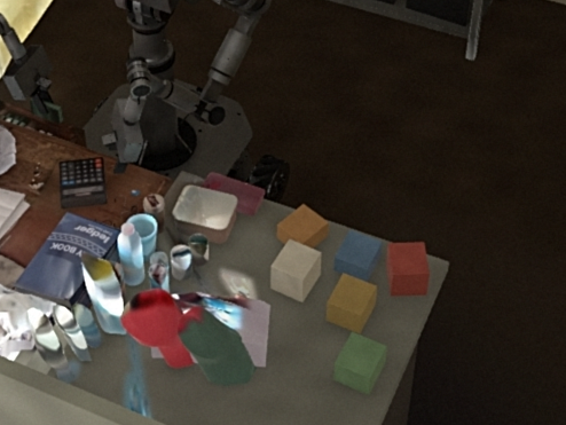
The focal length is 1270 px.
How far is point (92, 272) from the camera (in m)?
2.966
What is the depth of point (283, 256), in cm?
315.8
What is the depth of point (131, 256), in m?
3.133
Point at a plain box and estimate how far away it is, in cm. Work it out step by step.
Position in the image: (358, 245)
Opposite edges: (339, 249), (376, 262)
Size in pixels = sqrt((376 - 339)^2 + (262 - 249)^2) = 39 px
Real size ≈ 10.3 cm
Depth = focal length * real size / size in pixels = 1270 * 10.3 / 39 = 335.4 cm
